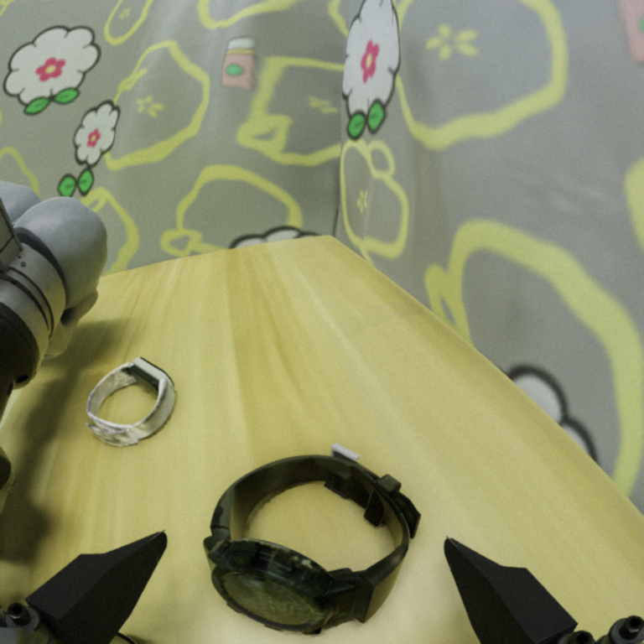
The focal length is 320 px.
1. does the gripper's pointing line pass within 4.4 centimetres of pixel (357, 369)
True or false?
false
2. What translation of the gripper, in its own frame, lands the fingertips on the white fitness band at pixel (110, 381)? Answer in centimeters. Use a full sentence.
In the gripper's own frame, the offset from the fingertips to the white fitness band at pixel (110, 381) is 14.9 centimetres left, 4.0 centimetres up and 9.5 centimetres forward.
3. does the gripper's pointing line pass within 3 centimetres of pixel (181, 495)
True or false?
false
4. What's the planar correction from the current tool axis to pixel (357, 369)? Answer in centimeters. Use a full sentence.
The alignment correction needed for pixel (357, 369) in the gripper's frame is 3.2 centimetres right and 5.2 centimetres up.
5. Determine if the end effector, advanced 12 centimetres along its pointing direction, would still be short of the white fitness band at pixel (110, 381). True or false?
false
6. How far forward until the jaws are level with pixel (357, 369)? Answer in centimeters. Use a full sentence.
The axial distance from the jaws to pixel (357, 369) is 11.9 centimetres.
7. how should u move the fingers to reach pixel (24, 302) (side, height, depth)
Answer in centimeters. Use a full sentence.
Seen from the gripper's frame, the fingertips reach pixel (24, 302) by moving 17.4 centimetres left, 9.1 centimetres up and 2.8 centimetres forward.
